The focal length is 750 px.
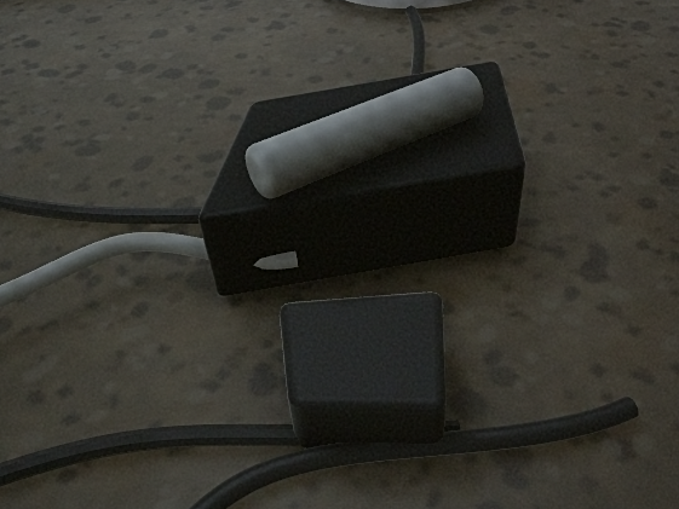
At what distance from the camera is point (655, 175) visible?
0.913 ft

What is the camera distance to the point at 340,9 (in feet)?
1.29

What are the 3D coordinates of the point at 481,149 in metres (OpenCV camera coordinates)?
(0.045, -0.033, 0.238)

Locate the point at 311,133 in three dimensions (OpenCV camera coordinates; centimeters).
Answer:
(-0.8, -3.6, 22.1)

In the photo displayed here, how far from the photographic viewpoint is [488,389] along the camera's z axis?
0.21m

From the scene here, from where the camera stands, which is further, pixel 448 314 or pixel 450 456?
pixel 448 314

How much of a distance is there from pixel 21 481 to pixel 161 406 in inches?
1.61

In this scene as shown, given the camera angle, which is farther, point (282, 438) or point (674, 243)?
point (674, 243)

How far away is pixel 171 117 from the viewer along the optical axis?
12.87 inches

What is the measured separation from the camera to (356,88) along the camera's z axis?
10.55 inches

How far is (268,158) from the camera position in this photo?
215mm

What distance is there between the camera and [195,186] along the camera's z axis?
29.1 centimetres

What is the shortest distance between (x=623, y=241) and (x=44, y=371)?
19.2 cm

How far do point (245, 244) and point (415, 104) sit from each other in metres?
0.07

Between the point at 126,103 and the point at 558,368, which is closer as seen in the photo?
the point at 558,368

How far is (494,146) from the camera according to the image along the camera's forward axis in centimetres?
23.8

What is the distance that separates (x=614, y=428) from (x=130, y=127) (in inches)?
8.97

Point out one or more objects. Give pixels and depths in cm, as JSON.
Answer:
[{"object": "power brick", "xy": [368, 155], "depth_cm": 23.0}, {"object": "small black block", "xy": [381, 366], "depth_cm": 19.4}]
